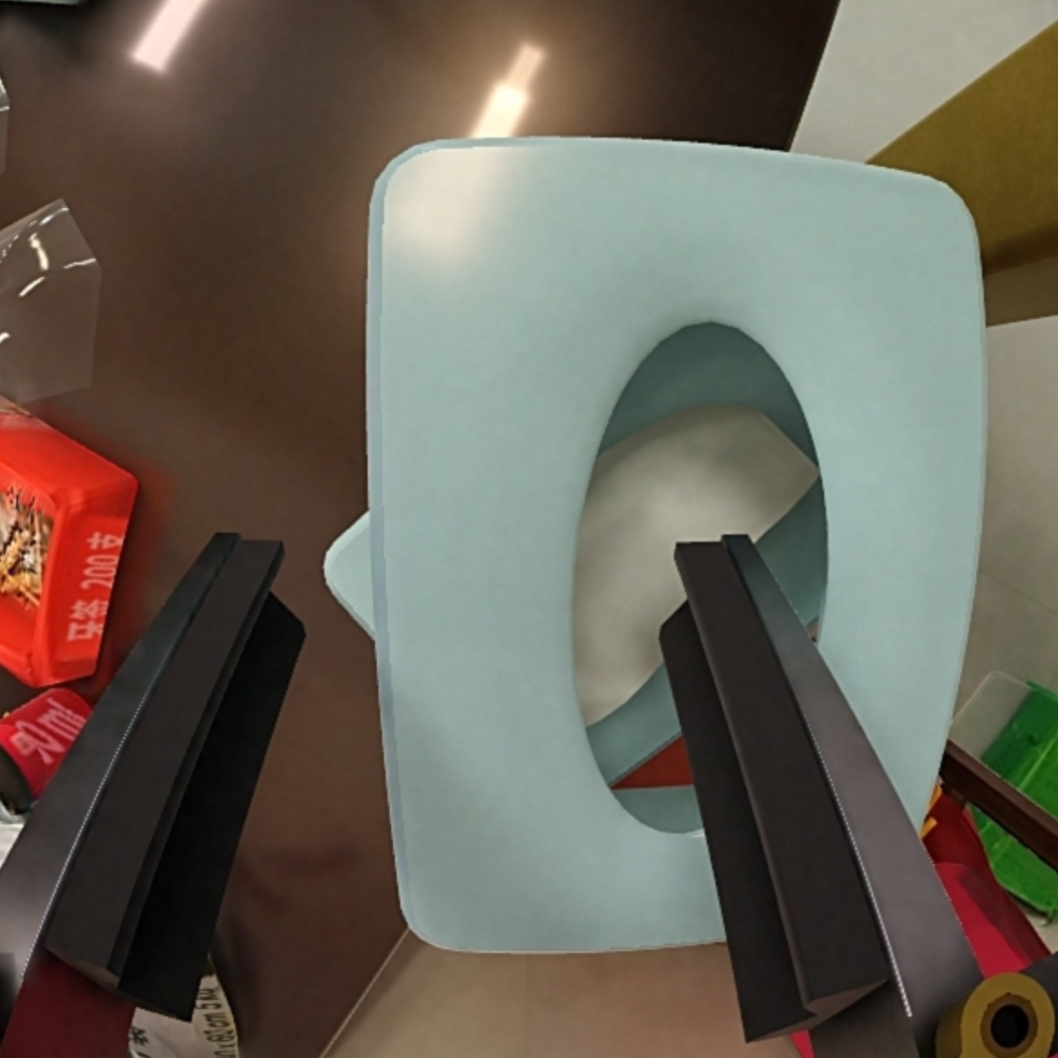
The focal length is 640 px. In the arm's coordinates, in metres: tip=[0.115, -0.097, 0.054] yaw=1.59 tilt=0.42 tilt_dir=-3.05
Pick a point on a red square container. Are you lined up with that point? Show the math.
Red square container: at (62, 625)
Spot straight below the gripper: (499, 514)
Gap right in the picture ~ -0.194 m
Gap up in the picture ~ -0.059 m
Picture right, in the arm's axes = (cos(yaw), sin(yaw)) = (cos(1.59), sin(1.59)) = (-0.019, 1.000)
Picture up, in the arm's axes = (-sin(yaw), cos(yaw)) = (-1.000, -0.019)
Move = gap right * picture right + gap up * picture up = -0.194 * (-0.019, 1.000) + (-0.059) * (-1.000, -0.019) = (0.063, -0.193) m
New position = tip + move = (0.115, -0.097) + (0.063, -0.193) = (0.178, -0.290) m
Length of the move = sqrt(0.063**2 + (-0.193)**2) = 0.203 m
Lined up (within 0.02 m)? 0.203 >= 0.02, so no
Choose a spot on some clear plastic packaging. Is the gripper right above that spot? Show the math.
Clear plastic packaging: at (48, 287)
Spot straight below the gripper: (499, 514)
Gap right in the picture ~ -0.207 m
Gap up in the picture ~ 0.090 m
Picture right, in the arm's axes = (cos(yaw), sin(yaw)) = (cos(1.59), sin(1.59)) = (-0.019, 1.000)
Picture up, in the arm's axes = (-sin(yaw), cos(yaw)) = (-1.000, -0.019)
Move = gap right * picture right + gap up * picture up = -0.207 * (-0.019, 1.000) + 0.090 * (-1.000, -0.019) = (-0.086, -0.209) m
New position = tip + move = (0.115, -0.097) + (-0.086, -0.209) = (0.029, -0.306) m
Length of the move = sqrt((-0.086)**2 + (-0.209)**2) = 0.226 m
Lined up (within 0.02 m)? 0.226 >= 0.02, so no
